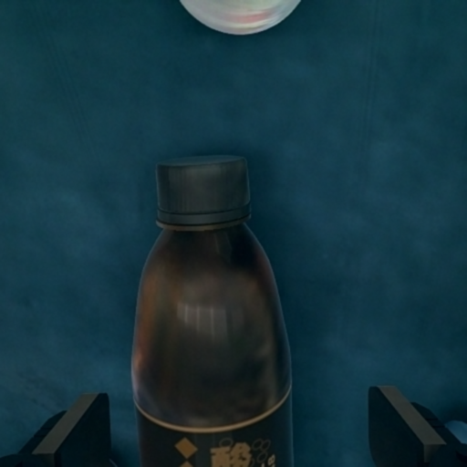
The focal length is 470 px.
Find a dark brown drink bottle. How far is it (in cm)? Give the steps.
Position in the image: (183, 361)
Opposite edges: (133, 342), (288, 338)
Apparent span = √((288 − 133)² + (342 − 338)²) = 155 px
Real span ≈ 5.2 cm
Depth = focal length × real span ÷ apparent span = 470 × 5.2 ÷ 155 = 15.8 cm
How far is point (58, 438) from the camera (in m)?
0.109
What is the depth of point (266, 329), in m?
0.151
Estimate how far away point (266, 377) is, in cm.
15.1
